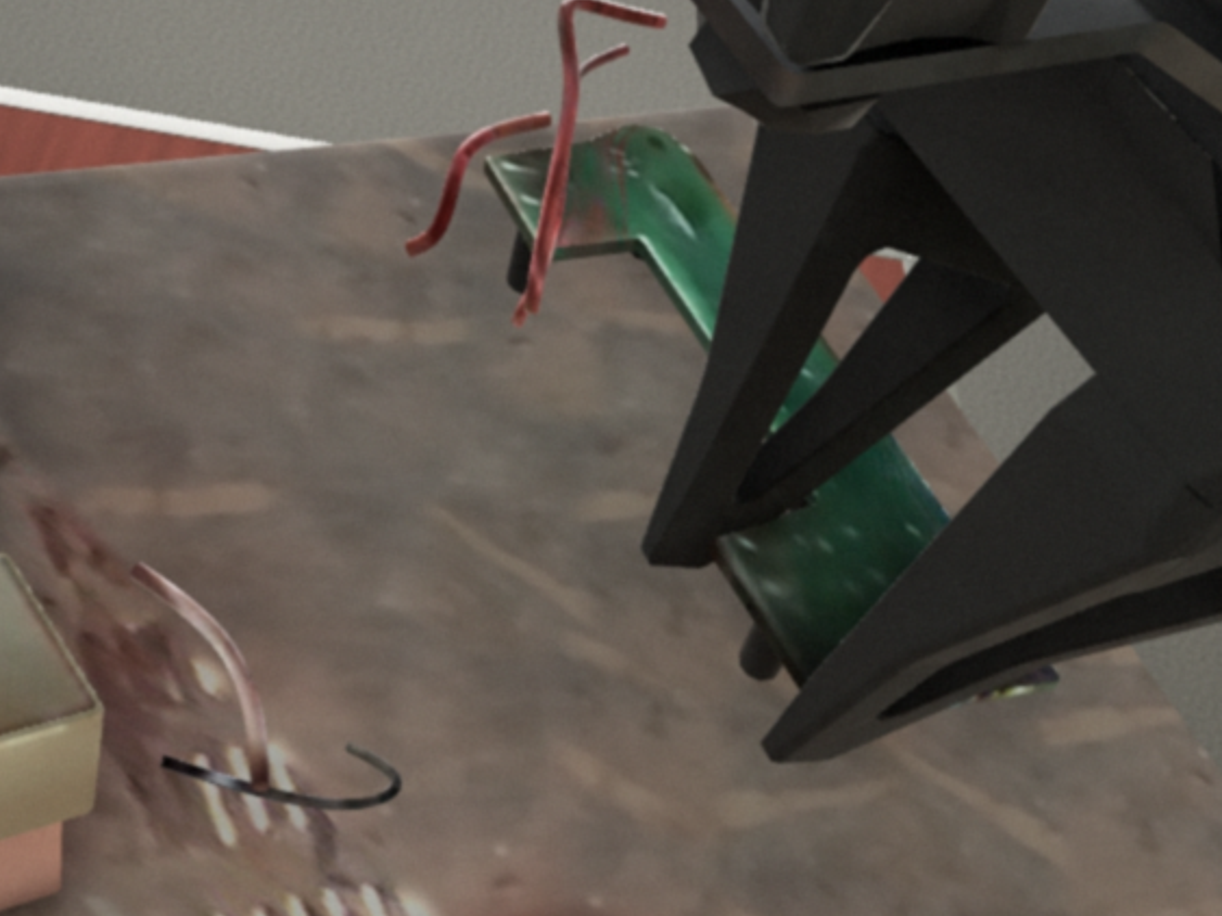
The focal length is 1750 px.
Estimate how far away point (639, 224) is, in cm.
29.5
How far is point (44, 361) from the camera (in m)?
0.30
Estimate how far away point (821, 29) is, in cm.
13.0
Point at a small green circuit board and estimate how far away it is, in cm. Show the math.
Pixel: (684, 218)
Edge pixels: (499, 154), (716, 184)
Span in the image = sqrt((716 - 499)^2 + (184 - 154)^2) = 219 px
Physical span ≈ 3.9 cm
Distance from the camera = focal length * physical span / span in the image = 1750 * 3.9 / 219 = 31.2 cm
